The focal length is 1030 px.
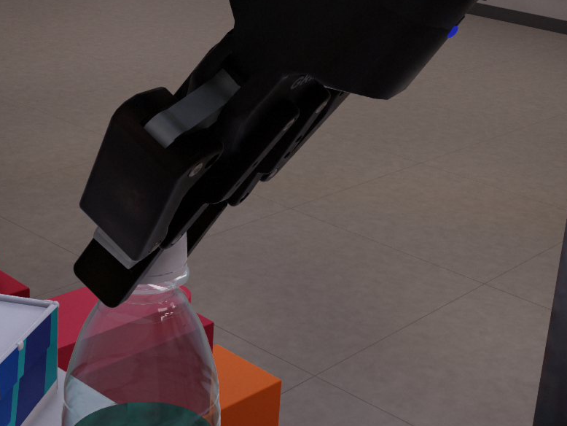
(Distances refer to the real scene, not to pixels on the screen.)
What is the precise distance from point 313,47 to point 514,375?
1.777 metres

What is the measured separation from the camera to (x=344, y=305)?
2.217 meters

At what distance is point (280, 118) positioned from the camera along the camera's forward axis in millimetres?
329

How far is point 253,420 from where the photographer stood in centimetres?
160.7

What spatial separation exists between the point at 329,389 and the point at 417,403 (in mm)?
162

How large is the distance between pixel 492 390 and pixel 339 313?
1.285 feet

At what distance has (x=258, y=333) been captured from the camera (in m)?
2.078

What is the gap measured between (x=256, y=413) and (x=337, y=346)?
46.7cm

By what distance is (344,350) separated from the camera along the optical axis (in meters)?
2.034

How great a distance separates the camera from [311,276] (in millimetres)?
2344

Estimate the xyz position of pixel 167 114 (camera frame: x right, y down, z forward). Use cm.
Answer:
(-3.3, -2.8, 29.7)

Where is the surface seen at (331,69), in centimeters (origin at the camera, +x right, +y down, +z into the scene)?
(1.4, -4.2, 30.2)

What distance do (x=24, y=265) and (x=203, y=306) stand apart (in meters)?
0.431

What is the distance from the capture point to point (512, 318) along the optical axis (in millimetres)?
2207

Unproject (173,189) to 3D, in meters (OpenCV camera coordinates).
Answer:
(-0.032, -0.007, 0.297)

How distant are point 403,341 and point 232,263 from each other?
0.486 metres

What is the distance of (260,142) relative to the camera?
1.091 ft

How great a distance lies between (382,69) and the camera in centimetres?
30.6
